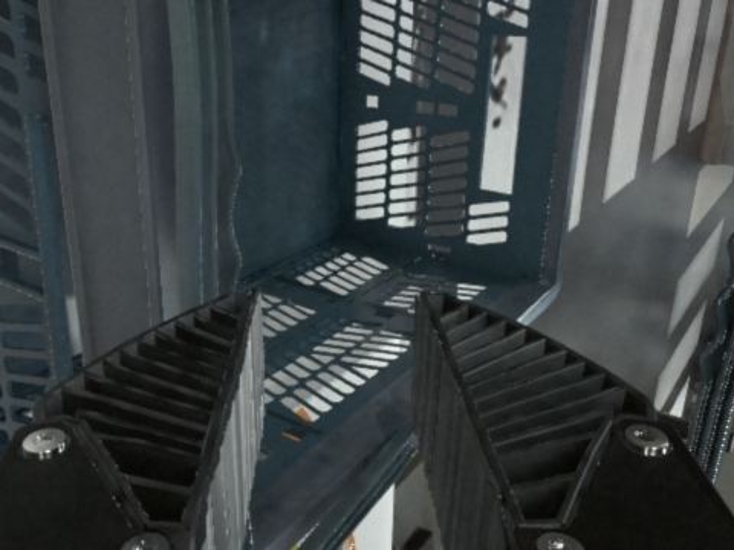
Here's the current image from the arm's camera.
Input: Does the grey blue plastic crate seen at 190,153 appear deeper in the image than point 326,16? Write 1 for yes and 0 for no.
Output: 0
Input: Depth check: which is nearer the camera, point 305,491 or point 522,547?
Output: point 522,547
Input: Okay, point 135,75 versus point 711,391: which one's closer to the camera?
Output: point 135,75
Input: Say the depth of point 254,388. Don't use digits.
Output: thirteen centimetres
Input: I'm wondering how far the grey blue plastic crate seen at 190,153 is from point 522,547. Don't use digits.
Output: ten centimetres
Input: What distance separates point 326,16 from point 254,388? Don't use digits.
Output: thirty-seven centimetres
